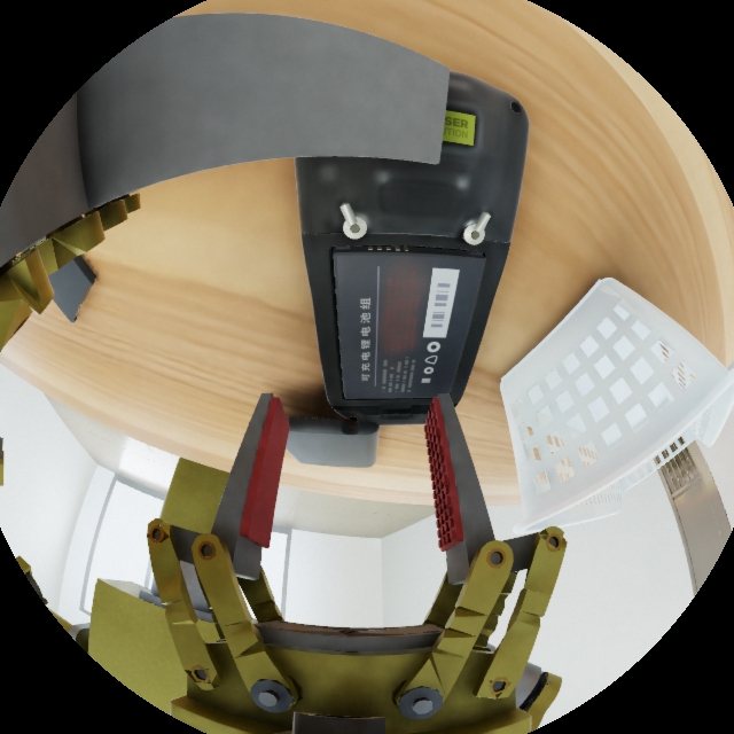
1. I'd like the distance from the camera to pixel x=262, y=259. Measure in centimeters. Leave out the unit.
10.2
2. What's the z-distance of the white plastic basket @ x=600, y=389 from the camera (centimeters)? Leave out the unit.
8.7
3. Tell me the distance from the viewpoint to the black battery cover @ x=315, y=436. Measure in centimeters. Leave out the unit.
14.2
4. distance from camera to pixel x=385, y=210 (centimeters)? Leave out the unit.
6.9
5. Find the depth of pixel x=523, y=353. Measure in centimeters. Leave out the unit.
13.9
